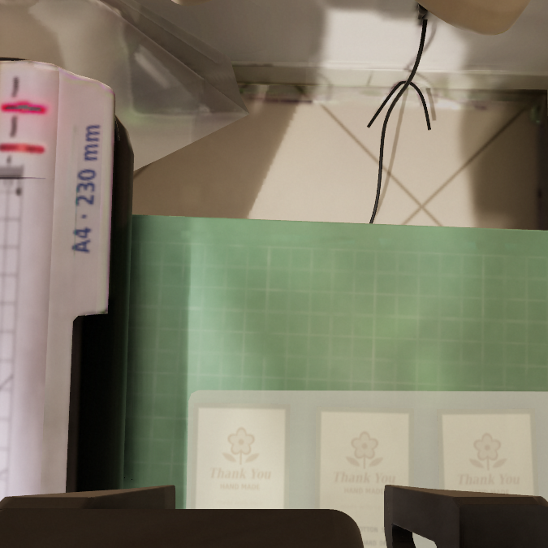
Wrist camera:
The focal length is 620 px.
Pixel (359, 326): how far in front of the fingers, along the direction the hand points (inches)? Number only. 3.9
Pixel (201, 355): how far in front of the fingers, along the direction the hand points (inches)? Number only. 3.8
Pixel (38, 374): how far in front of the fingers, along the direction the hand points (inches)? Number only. 1.3
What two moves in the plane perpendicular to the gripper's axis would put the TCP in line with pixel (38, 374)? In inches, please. left: 3.4 / up: 1.3
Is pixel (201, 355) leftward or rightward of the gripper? left
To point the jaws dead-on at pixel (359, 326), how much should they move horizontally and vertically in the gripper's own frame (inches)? right: 1.4 / up: 1.5
